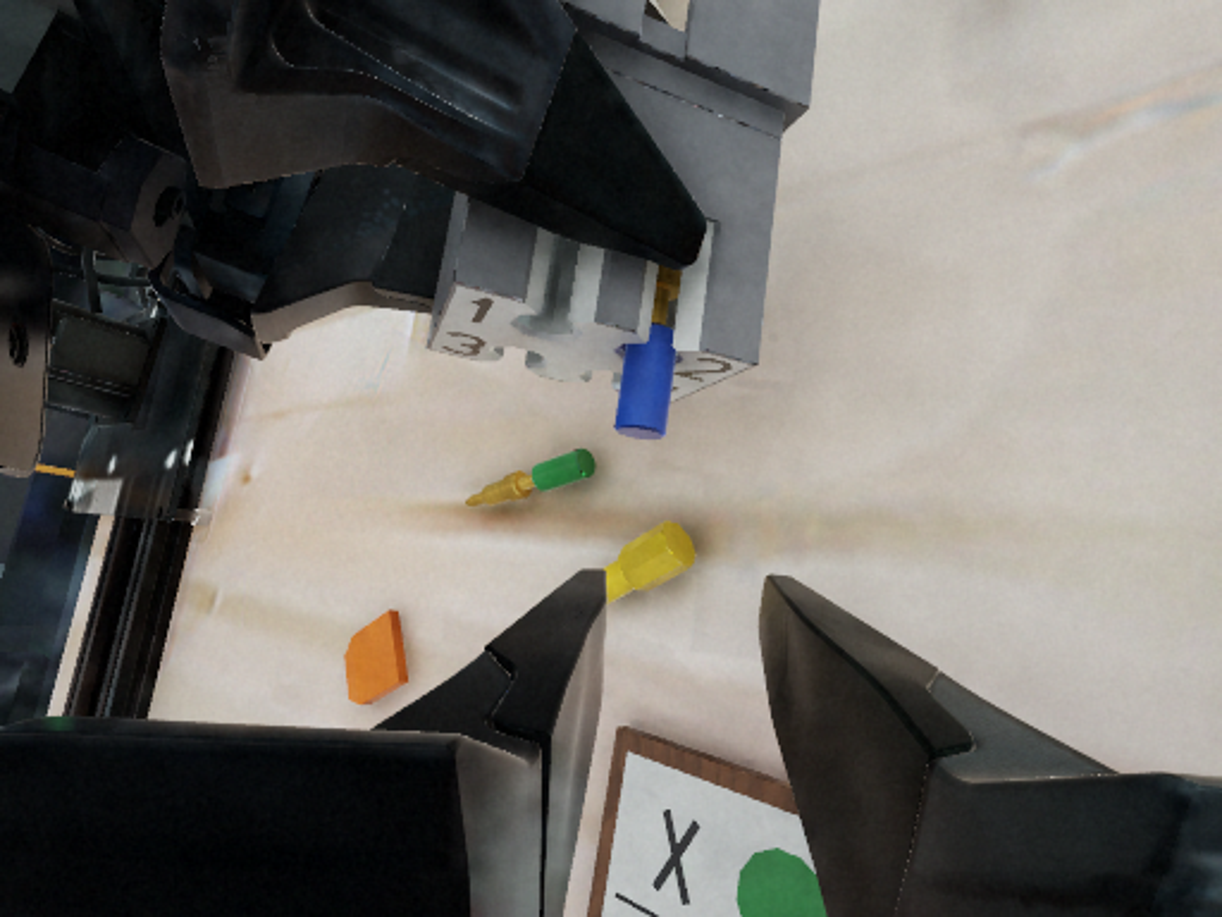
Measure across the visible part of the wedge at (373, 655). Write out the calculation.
Actual span ≈ 2.9 cm
Edge pixels: (369, 623), (380, 699)
Span in the image = √((380 − 369)² + (699 − 623)²) = 77 px
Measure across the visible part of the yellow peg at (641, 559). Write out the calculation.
Actual span ≈ 1.3 cm
Edge pixels: (632, 542), (656, 585)
Span in the image = √((656 − 632)² + (585 − 542)²) = 49 px
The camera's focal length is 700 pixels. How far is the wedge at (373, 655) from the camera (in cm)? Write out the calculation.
Distance from the camera = focal length × actual span / span in the image = 700 × 2.9 / 77 = 26.4 cm
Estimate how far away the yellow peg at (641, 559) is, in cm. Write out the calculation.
Distance from the camera = focal length × actual span / span in the image = 700 × 1.3 / 49 = 18.6 cm
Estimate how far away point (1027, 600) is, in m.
0.140
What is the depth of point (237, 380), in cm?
41.9
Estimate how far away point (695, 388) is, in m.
0.146
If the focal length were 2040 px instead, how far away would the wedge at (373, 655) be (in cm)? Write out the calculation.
Distance from the camera = focal length × actual span / span in the image = 2040 × 2.9 / 77 = 76.8 cm
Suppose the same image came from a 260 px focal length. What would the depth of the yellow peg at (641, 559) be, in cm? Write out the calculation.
Distance from the camera = focal length × actual span / span in the image = 260 × 1.3 / 49 = 6.9 cm
